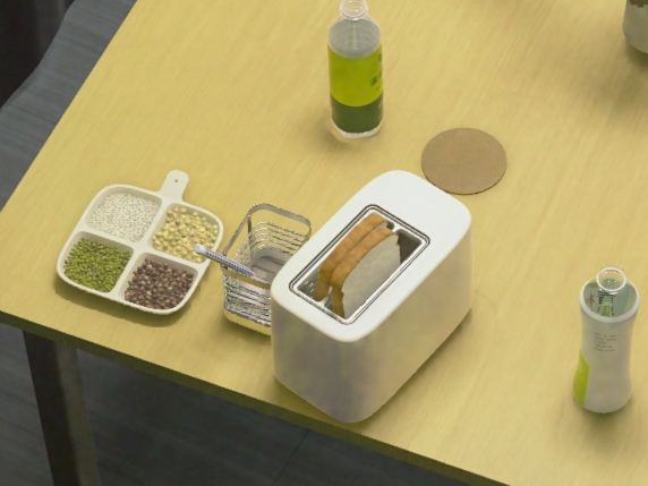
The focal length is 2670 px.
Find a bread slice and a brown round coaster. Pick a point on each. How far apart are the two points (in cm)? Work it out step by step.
Bread slice: pixel (372, 226), depth ≈ 279.8 cm
Brown round coaster: pixel (480, 164), depth ≈ 311.9 cm
Offset across the image ≈ 13.6 cm
Depth offset = 311.9 − 279.8 = 32.1 cm
Straight-line distance = √(offset across the image² + depth offset²) = √(13.6² + 32.1²) = 34.9 cm
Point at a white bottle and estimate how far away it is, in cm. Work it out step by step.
Location: (611, 342)
Edge pixels: (580, 335), (631, 339)
Apparent size = √((631 − 580)² + (339 − 335)²) = 51 px
Real size ≈ 5.5 cm
Depth = focal length × real size / apparent size = 2670 × 5.5 / 51 = 287.9 cm
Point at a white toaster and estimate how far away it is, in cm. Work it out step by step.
Location: (425, 308)
Edge pixels: (283, 385), (463, 205)
Apparent size = √((463 − 283)² + (385 − 205)²) = 255 px
Real size ≈ 27.6 cm
Depth = focal length × real size / apparent size = 2670 × 27.6 / 255 = 289.0 cm
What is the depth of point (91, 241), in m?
3.03
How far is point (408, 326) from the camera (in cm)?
284.0
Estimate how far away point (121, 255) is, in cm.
301.8
